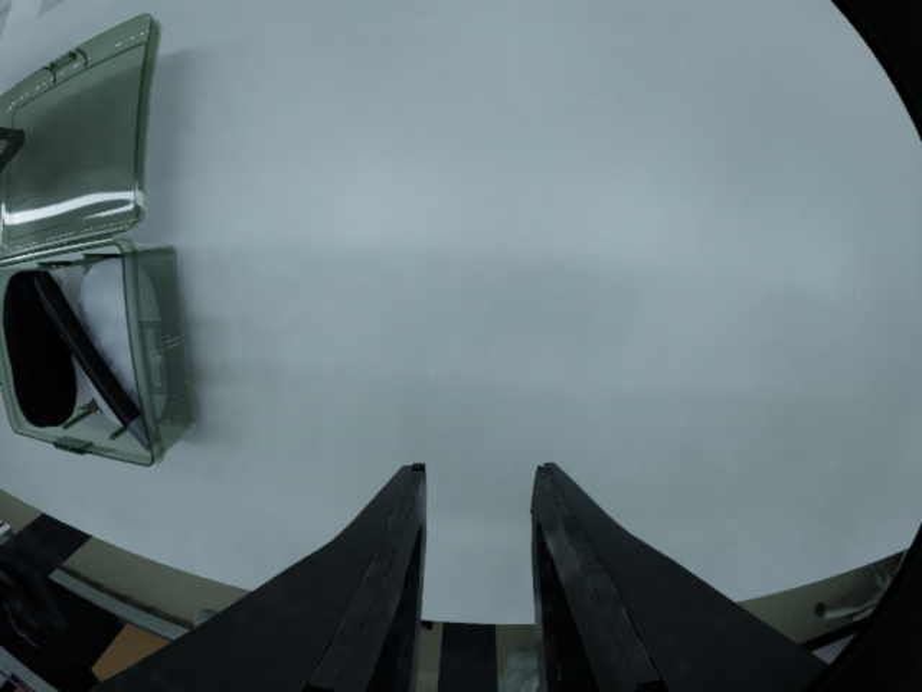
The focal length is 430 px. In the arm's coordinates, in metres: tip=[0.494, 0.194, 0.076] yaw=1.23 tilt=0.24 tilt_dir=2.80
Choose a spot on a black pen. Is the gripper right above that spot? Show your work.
Black pen: pixel (79, 343)
Spot straight below the gripper: (476, 357)
Offset right in the image ~ -0.211 m
Offset up in the image ~ 0.017 m
Image right, in the arm's axes = (cos(yaw), sin(yaw)) = (cos(1.23), sin(1.23)) = (0.334, 0.942)
Image up, in the arm's axes = (-sin(yaw), cos(yaw)) = (-0.942, 0.334)
Move = offset right * image right + offset up * image up = -0.211 * (0.334, 0.942) + 0.017 * (-0.942, 0.334) = (-0.086, -0.193) m
Target = tip + move = (0.494, 0.194) + (-0.086, -0.193) = (0.408, 0.001) m
Distance to move = sqrt((-0.086)**2 + (-0.193)**2) = 0.211 m
Lined up (within 0.02 m)? 0.211 >= 0.02, so no
